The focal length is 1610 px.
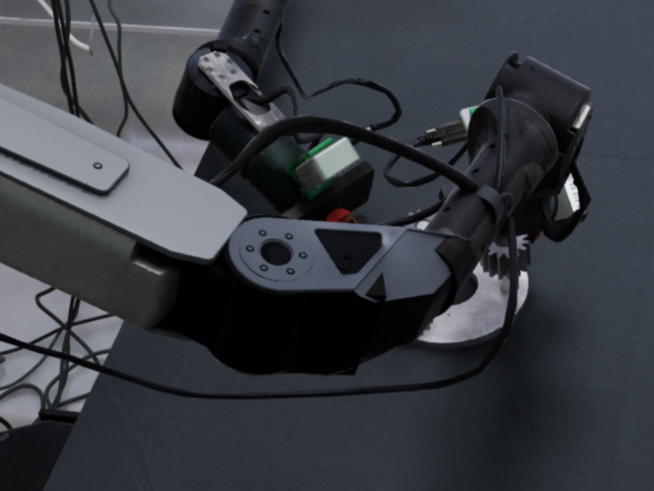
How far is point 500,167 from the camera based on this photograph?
102.6cm

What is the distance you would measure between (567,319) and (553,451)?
14.3 centimetres

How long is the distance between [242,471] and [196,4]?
1.396m

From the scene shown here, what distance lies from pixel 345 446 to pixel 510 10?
600 mm

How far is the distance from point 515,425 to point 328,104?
46.0 cm

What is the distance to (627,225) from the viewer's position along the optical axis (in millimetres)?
1424

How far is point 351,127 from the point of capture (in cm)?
98.1

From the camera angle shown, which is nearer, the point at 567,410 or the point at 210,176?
the point at 567,410

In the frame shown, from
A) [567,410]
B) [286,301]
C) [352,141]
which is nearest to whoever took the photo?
[286,301]

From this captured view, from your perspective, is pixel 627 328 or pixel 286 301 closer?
pixel 286 301

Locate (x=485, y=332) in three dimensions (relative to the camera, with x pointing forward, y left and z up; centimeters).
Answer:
(133.9, -13.2, -7.2)

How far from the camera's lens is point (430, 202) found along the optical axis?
4.852 ft

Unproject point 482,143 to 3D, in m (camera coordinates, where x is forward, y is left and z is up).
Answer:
(1.081, -0.104, 0.068)

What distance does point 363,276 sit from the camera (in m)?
0.928

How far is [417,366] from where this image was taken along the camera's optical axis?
1.332m

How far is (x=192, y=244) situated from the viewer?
91.8 centimetres

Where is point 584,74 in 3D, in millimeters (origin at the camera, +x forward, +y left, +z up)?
(1589, -254, 169)

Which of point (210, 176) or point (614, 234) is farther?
point (210, 176)

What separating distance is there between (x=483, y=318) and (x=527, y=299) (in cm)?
4.8

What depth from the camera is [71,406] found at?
2575 millimetres

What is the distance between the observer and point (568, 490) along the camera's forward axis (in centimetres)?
122.0

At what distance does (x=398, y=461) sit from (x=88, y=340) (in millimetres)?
1490

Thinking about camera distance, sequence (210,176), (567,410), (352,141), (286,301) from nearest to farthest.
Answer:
(286,301)
(567,410)
(352,141)
(210,176)
